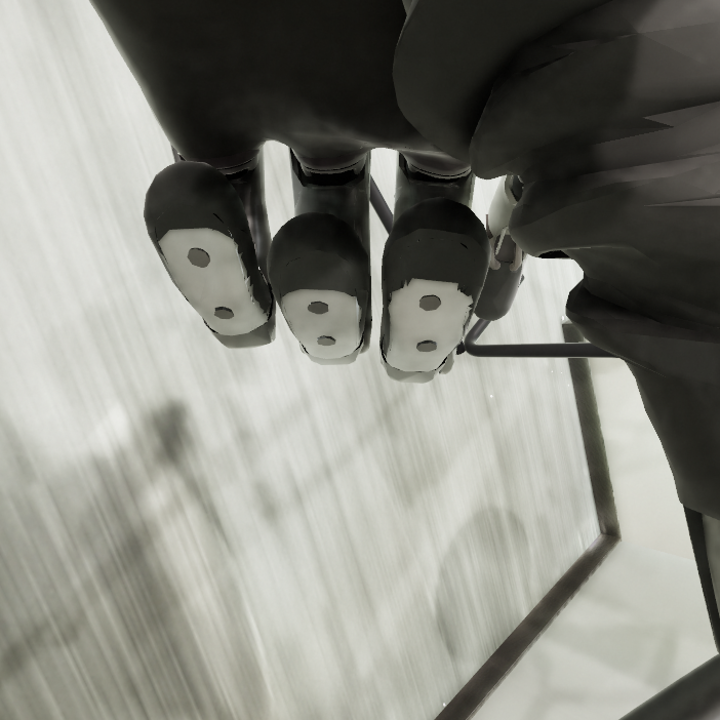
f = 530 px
Operator: Pixel (147,207) and pixel (387,223): which one is nearer to the camera?
Robot: Pixel (147,207)
Operator: Now determine: pixel (594,461) or pixel (185,142), which is farther from the camera?
Robot: Pixel (594,461)
Operator: How far from the camera would you say pixel (645,123) is?
Robot: ~2.9 centimetres
Operator: Now find how far pixel (589,346) is from pixel (147,207).
Robot: ~70.9 centimetres
Operator: Is pixel (283,227) more in the foreground than pixel (589,346)?
Robot: Yes
